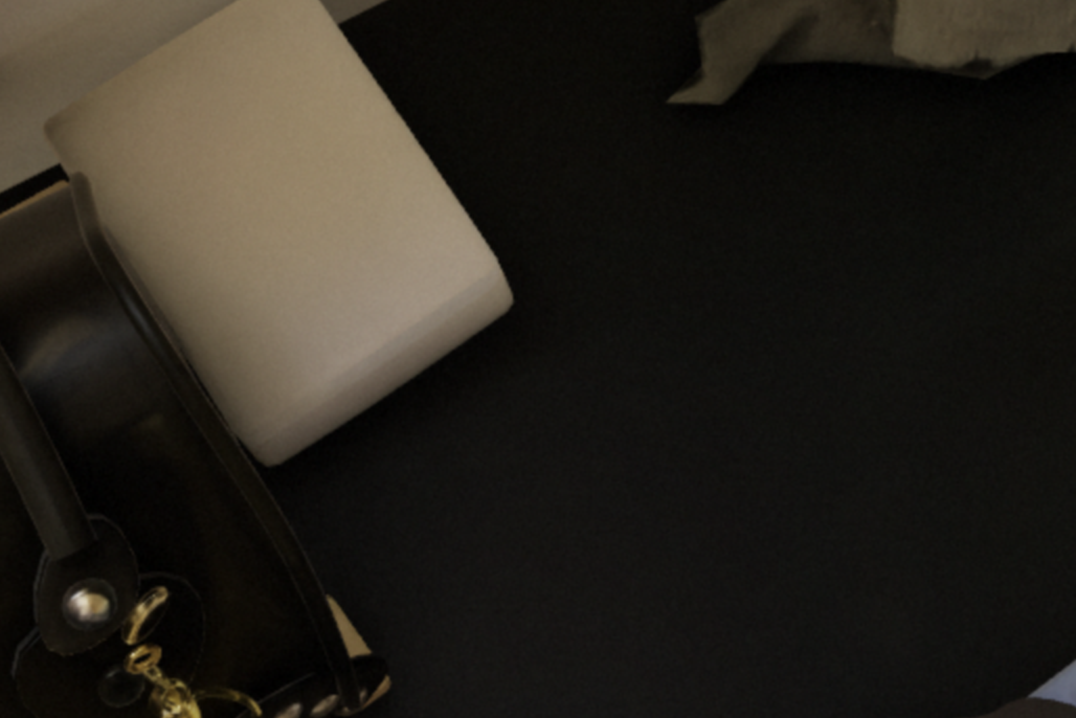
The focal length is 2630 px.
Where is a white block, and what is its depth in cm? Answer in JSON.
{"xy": [275, 277], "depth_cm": 80.4}
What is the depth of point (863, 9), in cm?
89.6
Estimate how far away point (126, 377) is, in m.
0.67
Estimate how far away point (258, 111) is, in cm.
82.2
